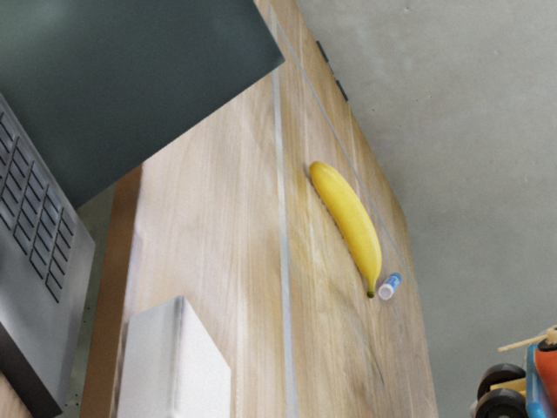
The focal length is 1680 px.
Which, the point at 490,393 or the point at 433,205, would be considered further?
the point at 433,205

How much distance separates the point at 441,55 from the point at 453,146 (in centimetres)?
15.4

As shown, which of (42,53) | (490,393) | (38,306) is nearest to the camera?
(38,306)

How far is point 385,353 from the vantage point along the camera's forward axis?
6.557 feet

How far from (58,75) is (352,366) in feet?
2.28

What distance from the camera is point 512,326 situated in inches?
107.43

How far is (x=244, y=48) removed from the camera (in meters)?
1.25

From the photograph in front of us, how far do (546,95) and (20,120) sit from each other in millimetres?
1482

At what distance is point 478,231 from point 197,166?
1.21 meters

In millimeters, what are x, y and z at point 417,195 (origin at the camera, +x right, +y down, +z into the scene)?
(216, -21, 2612)

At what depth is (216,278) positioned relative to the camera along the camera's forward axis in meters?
1.41

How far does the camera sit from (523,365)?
1.97 meters

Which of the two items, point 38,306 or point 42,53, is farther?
point 42,53

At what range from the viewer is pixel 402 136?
256.3cm

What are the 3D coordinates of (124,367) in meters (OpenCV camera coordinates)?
(-0.099, 0.102, 1.088)

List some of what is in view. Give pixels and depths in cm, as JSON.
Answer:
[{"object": "marker", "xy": [385, 291], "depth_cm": 210.9}, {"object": "banana", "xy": [368, 262], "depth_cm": 203.7}]

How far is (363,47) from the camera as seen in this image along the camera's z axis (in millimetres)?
2493

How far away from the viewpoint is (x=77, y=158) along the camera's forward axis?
3.955ft
